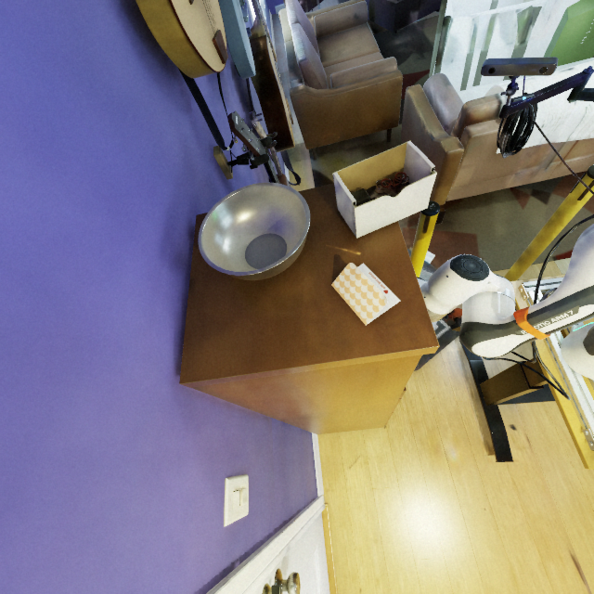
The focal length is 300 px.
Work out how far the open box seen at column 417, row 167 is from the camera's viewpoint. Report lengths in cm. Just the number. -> 50.4
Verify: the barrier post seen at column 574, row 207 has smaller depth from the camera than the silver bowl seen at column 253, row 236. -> no
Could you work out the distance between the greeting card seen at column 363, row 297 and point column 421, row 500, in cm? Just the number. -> 157.8
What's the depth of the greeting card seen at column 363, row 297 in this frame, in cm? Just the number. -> 46.4
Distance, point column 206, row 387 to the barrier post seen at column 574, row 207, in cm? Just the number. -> 143.1
